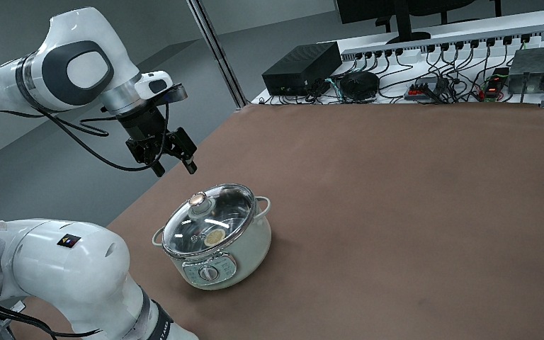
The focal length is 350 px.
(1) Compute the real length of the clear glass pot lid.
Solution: 235 millimetres
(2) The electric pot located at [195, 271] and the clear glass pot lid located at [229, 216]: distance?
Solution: 138 millimetres
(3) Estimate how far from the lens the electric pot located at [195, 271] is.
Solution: 761 millimetres
